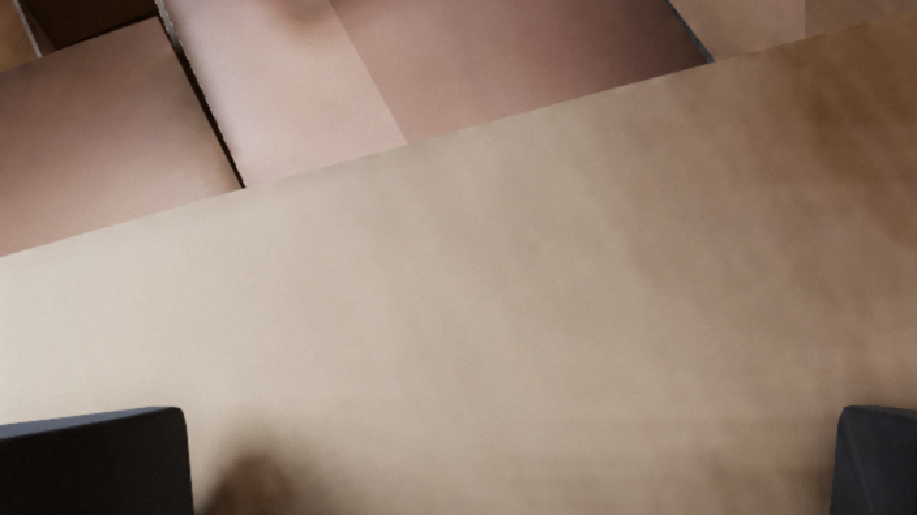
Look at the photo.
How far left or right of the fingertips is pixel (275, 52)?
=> Left 9.0 centimetres
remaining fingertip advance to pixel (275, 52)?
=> About 38.6 centimetres
